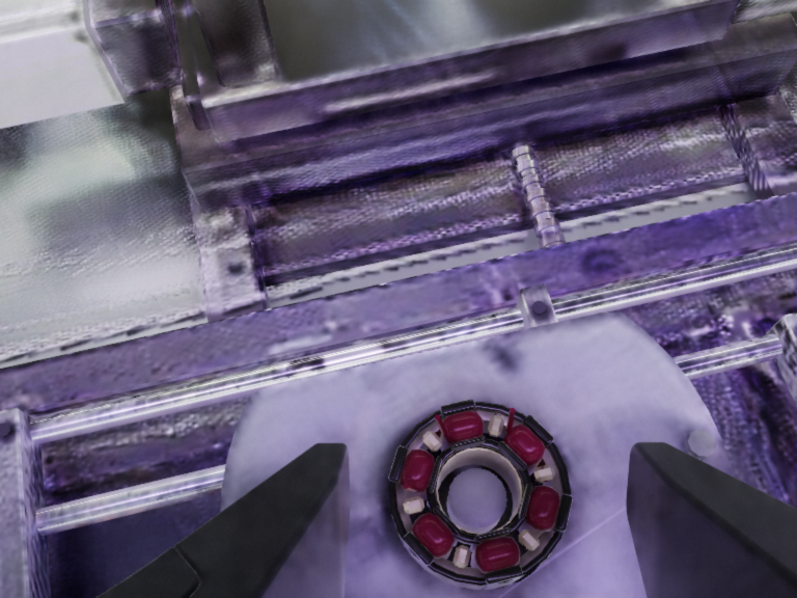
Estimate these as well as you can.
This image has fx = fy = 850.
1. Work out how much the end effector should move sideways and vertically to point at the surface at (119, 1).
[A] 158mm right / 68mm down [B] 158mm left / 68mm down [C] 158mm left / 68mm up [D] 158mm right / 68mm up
[C]
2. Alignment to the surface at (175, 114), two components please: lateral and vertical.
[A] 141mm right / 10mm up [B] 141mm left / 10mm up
[B]
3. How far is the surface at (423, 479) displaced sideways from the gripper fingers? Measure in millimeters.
8mm left
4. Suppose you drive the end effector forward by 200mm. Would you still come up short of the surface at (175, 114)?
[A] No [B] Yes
[B]
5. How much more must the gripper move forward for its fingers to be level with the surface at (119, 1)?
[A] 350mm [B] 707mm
[A]
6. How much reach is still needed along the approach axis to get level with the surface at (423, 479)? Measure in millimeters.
12mm
